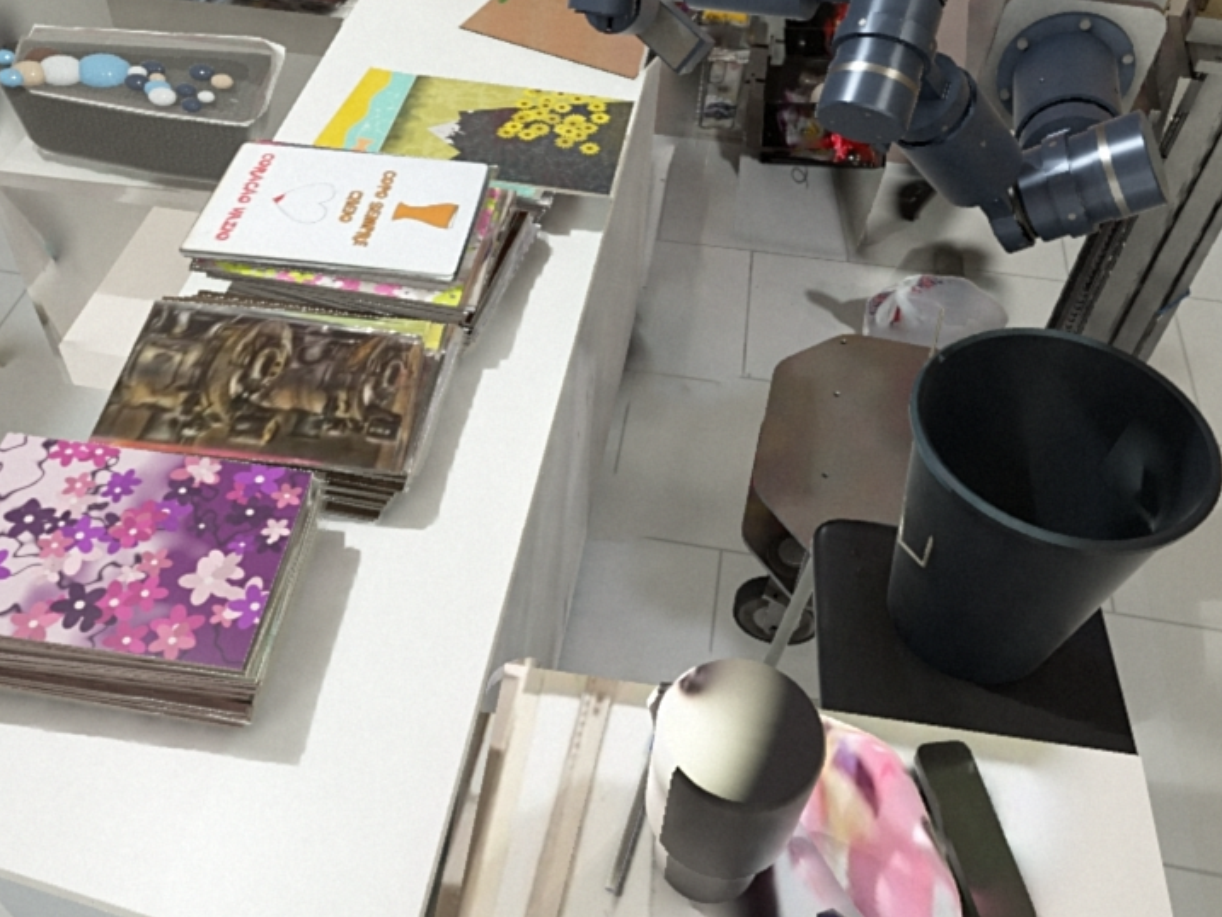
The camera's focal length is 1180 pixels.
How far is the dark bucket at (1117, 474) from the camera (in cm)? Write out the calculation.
Physical size: about 38.6 cm
Edge pixels: (1023, 676), (1085, 336)
Apparent size = sqrt((1085 - 1023)^2 + (676 - 336)^2) = 346 px
Depth = focal length * physical size / apparent size = 1180 * 38.6 / 346 = 131.6 cm
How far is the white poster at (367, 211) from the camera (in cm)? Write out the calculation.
Physical size: about 29.1 cm
Edge pixels: (209, 199), (471, 220)
Apparent size = sqrt((471 - 209)^2 + (220 - 199)^2) = 263 px
Depth = focal length * physical size / apparent size = 1180 * 29.1 / 263 = 130.6 cm
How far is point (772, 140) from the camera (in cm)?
283.1
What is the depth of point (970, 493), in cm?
112.4
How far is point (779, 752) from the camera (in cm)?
76.1
